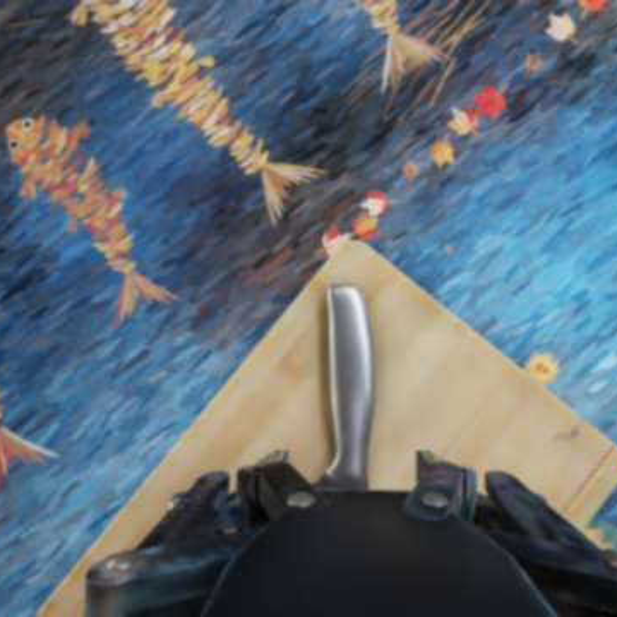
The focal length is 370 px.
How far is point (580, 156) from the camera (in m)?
0.27
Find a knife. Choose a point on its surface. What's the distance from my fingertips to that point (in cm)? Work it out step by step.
Where the fingertips would meet: at (351, 465), depth ≈ 18.6 cm
Knife: at (353, 352), depth ≈ 22.6 cm
Forward = object depth - fingertip depth = 22.6 - 18.6 = 4.0 cm
Right of the fingertips ≈ 0.3 cm
Down from the fingertips ≈ -5.1 cm
Straight-line distance = √(forward² + right² + down²) = √(4.0² + 0.3² + (-5.1)²) = 6.5 cm
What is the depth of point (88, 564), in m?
0.24
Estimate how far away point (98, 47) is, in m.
0.27
